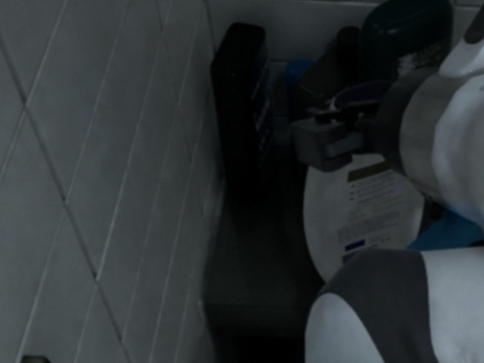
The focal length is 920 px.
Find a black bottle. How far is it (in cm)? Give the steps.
Pixel: (249, 145)
Edges: (235, 23), (252, 188)
Size in pixels = √((252 − 235)² + (188 − 23)²) = 166 px
True size ≈ 15.9 cm
Distance = focal length × true size ÷ size in pixels = 920 × 15.9 ÷ 166 = 88.1 cm
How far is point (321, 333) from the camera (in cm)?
44.0
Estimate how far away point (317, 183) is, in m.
0.740
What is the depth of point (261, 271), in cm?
87.8
